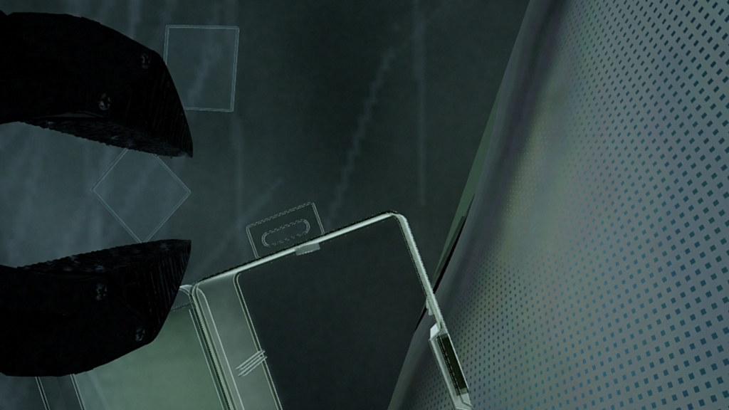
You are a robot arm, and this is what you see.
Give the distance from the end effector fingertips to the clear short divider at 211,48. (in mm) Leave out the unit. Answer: 133
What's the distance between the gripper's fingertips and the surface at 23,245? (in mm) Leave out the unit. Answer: 196
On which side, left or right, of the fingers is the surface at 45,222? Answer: left
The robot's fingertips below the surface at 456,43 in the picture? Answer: yes
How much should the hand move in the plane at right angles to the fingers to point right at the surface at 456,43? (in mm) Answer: 120 right; 87 up
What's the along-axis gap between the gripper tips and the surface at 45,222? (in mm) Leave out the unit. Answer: 105
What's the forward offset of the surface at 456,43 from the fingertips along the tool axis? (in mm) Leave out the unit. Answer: 80
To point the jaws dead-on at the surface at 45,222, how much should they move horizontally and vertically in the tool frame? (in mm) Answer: 144 left; 15 down
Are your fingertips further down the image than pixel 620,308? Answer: no
